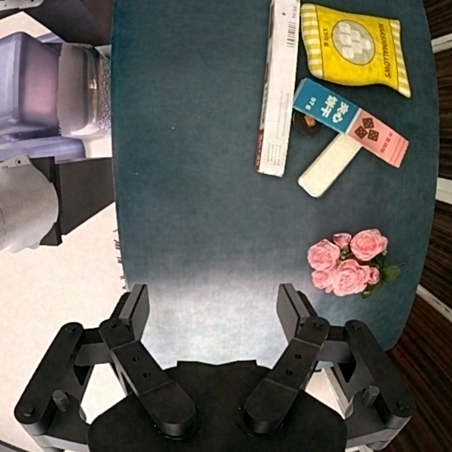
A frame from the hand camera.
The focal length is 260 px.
How far away is the long white carton @ 277,129 from the hand's fingertips? Reply in plain English.
roughly 12.4 in
Camera view: the pink rose bouquet left or right of the gripper? Reply in plain English.
Right, no doubt.
Which way should I jog the tool to line it up with point 232,160, left or right? Reply in plain English.
From what I can see, right.
In the direction the fingers point, how far is the pink rose bouquet ahead of the jaws? Reply in plain English.
9.0 in ahead.
